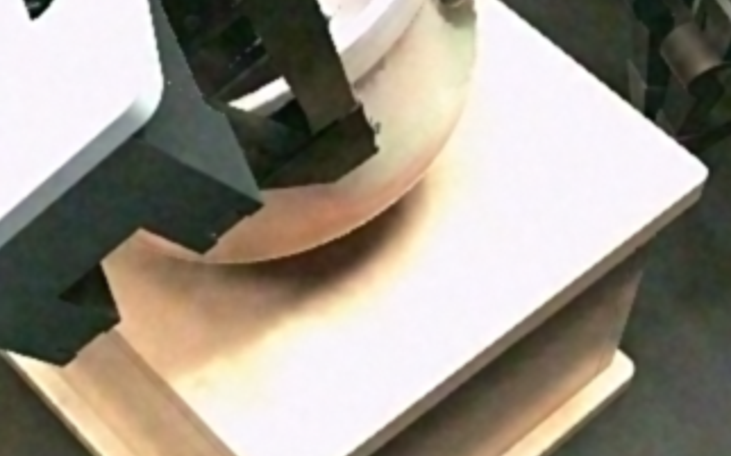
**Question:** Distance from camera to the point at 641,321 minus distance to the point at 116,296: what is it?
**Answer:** Approx. 13.3 centimetres.

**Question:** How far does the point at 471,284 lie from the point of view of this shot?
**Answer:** Approx. 32.4 centimetres.

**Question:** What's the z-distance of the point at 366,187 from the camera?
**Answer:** Approx. 29.1 centimetres.

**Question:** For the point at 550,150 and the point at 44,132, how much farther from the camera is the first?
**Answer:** Approx. 20.6 centimetres.

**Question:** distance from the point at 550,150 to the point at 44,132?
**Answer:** Approx. 22.2 centimetres.

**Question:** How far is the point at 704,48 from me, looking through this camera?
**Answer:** Approx. 39.9 centimetres.

